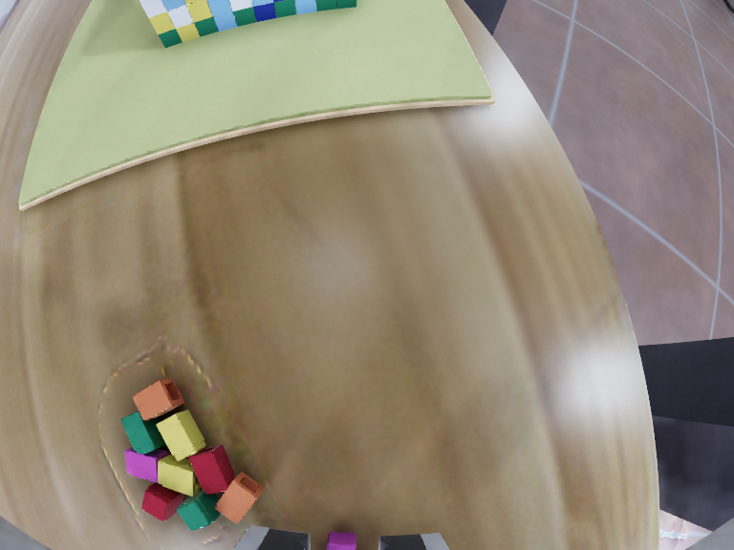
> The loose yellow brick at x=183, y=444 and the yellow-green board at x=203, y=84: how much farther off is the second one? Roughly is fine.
3 centimetres
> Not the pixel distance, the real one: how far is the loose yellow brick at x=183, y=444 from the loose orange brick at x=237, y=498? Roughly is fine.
2 centimetres
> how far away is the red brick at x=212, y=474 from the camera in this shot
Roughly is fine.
7 centimetres
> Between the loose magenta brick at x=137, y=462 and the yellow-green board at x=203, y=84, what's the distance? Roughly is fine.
12 centimetres
